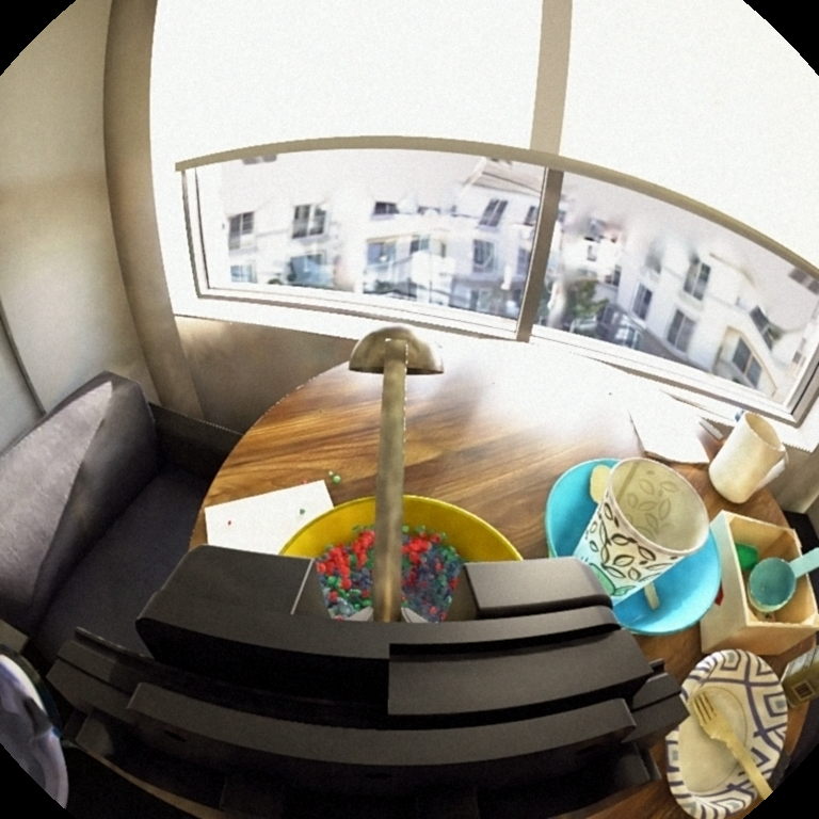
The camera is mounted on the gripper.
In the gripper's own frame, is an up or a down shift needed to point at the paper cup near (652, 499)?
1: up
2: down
2
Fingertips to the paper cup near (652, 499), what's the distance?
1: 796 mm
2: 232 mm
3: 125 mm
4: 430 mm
2
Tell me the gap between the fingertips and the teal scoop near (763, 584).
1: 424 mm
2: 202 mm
1
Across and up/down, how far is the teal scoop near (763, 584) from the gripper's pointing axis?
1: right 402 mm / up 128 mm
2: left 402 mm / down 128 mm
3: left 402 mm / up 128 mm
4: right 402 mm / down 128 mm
4
